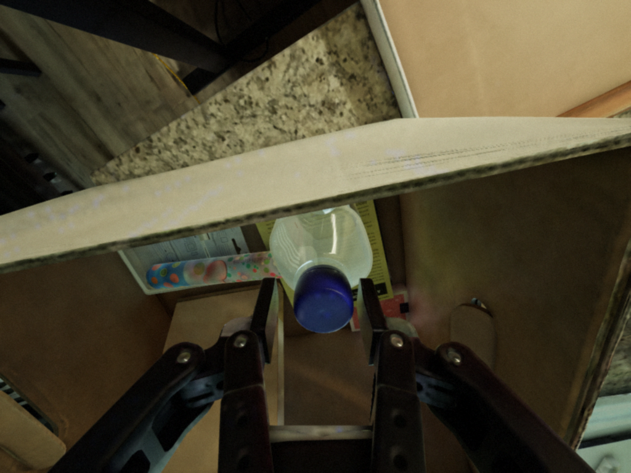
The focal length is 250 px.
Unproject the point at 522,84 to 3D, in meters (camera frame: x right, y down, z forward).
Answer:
(0.218, -0.160, 0.265)

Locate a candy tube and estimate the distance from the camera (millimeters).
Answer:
(169, 274), 313 millimeters

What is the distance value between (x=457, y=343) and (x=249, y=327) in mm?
79

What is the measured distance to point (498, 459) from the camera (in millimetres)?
74

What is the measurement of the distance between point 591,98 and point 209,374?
1.404 feet

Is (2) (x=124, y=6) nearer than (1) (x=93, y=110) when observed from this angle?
Yes

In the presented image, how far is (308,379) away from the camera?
1.190 ft

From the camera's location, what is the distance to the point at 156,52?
0.569 meters

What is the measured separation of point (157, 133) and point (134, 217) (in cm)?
26.2

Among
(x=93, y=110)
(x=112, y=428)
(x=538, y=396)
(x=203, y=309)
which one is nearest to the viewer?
(x=112, y=428)

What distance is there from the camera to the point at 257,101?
277 millimetres

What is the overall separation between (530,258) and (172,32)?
735 mm

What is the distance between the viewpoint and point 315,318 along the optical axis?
12.2 cm

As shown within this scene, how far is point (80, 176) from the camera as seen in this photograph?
1.169m

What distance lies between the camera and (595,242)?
7.4 centimetres

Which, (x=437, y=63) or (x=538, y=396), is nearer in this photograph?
(x=538, y=396)

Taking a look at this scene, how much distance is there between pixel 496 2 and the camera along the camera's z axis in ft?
0.775

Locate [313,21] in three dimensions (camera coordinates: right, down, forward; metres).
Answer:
(-0.006, -0.776, 0.907)
